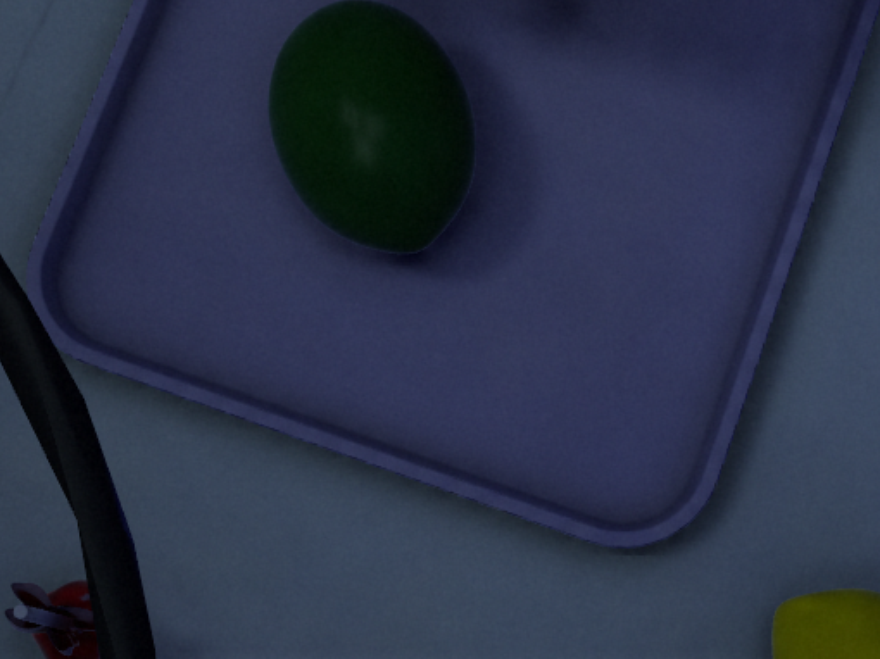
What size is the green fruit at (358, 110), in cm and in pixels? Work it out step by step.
Actual span ≈ 6.8 cm
Edge pixels: (286, 38), (458, 211)
Span in the image = √((458 - 286)² + (211 - 38)²) = 244 px
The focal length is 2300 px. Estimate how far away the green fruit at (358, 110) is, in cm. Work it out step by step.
Distance from the camera = focal length · actual span / span in the image = 2300 · 6.8 / 244 = 64.1 cm
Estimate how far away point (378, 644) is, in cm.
65.3
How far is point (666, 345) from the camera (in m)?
0.667
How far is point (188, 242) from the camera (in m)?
0.678
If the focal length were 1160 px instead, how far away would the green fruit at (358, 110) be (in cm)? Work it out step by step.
Distance from the camera = focal length · actual span / span in the image = 1160 · 6.8 / 244 = 32.3 cm
